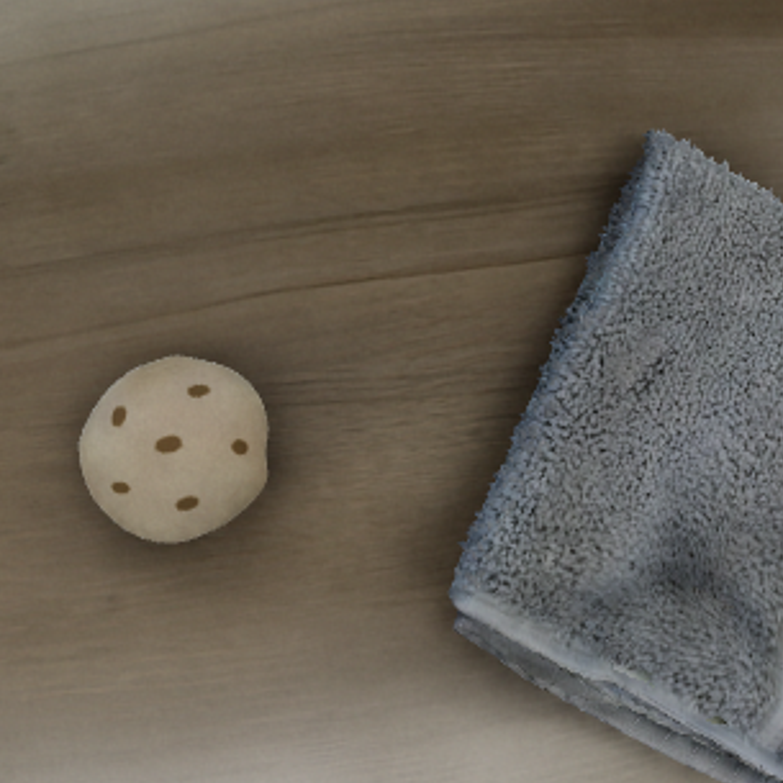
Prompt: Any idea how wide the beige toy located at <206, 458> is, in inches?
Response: 2.1in

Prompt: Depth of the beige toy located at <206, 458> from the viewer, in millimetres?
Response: 251mm

